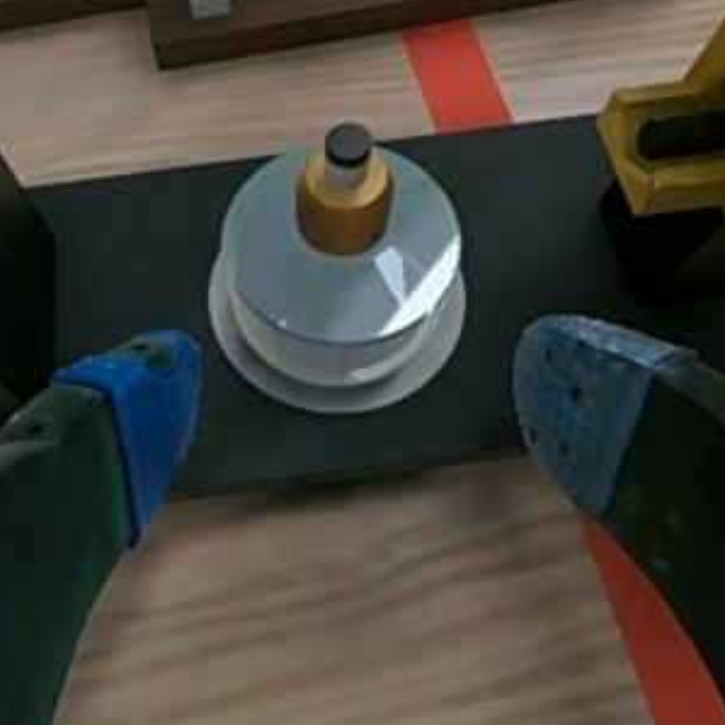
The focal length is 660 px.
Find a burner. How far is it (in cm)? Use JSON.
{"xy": [321, 277], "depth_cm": 11.2}
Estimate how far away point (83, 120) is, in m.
0.178
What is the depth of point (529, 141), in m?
0.154
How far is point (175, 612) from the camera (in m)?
0.127
